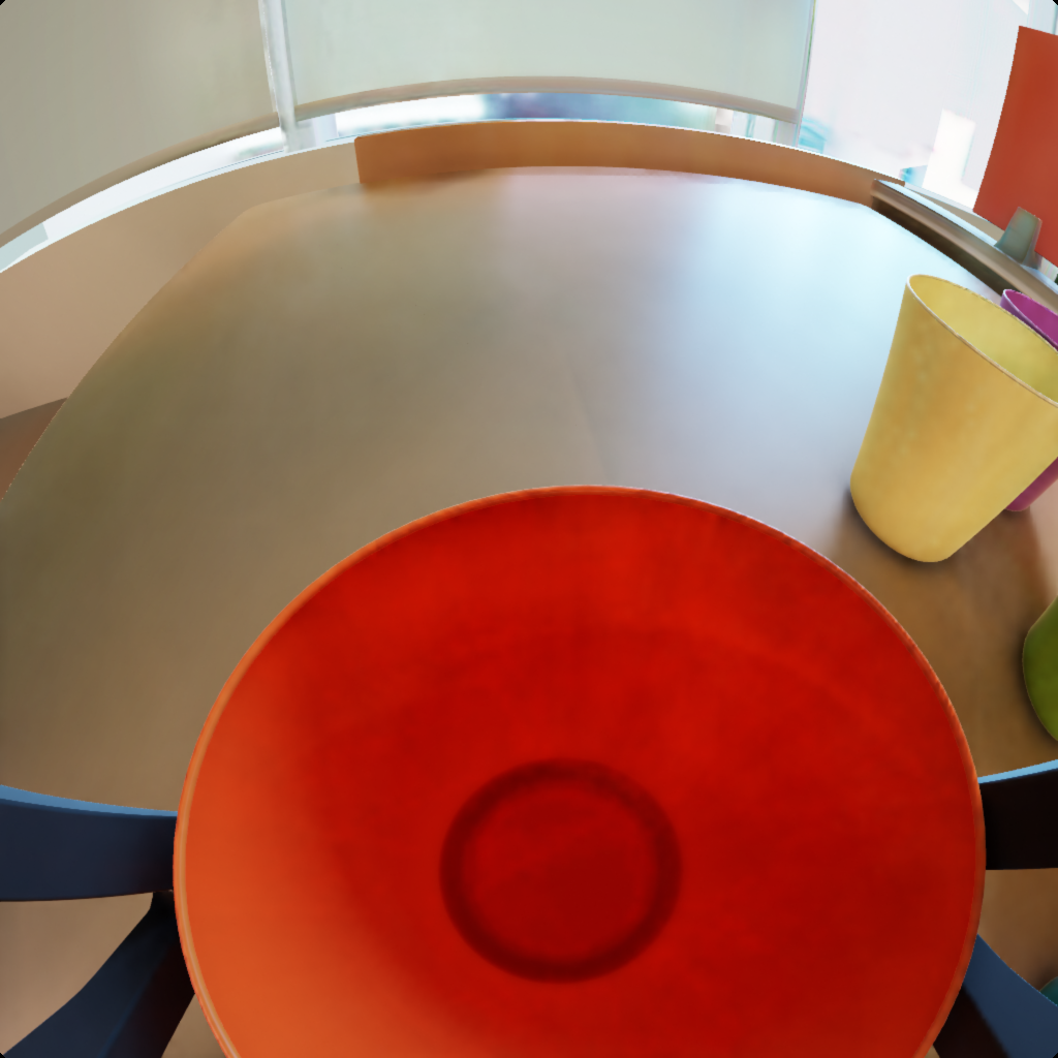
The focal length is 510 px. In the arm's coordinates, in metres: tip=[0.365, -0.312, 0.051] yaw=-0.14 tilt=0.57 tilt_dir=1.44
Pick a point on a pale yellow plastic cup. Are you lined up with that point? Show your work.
Pale yellow plastic cup: pixel (929, 448)
Where the gripper would land: (536, 884)
Error right in the image ≈ 0.121 m
Error up in the image ≈ 0.098 m
Image right, in the arm's axes = (cos(yaw), sin(yaw)) = (cos(-0.14), sin(-0.14)) = (0.990, -0.140)
Image up, in the arm's axes = (-sin(yaw), cos(yaw)) = (0.140, 0.990)
Move = error right × image right + error up × image up = 0.121 × (0.990, -0.140) + 0.098 × (0.140, 0.990) = (0.134, 0.080) m
New position = tip + move = (0.365, -0.312) + (0.134, 0.080) = (0.499, -0.232) m
Length of the move = √(0.134² + 0.080²) = 0.156 m
Lined up (within 0.02 m)? 0.156 ≥ 0.02, so no
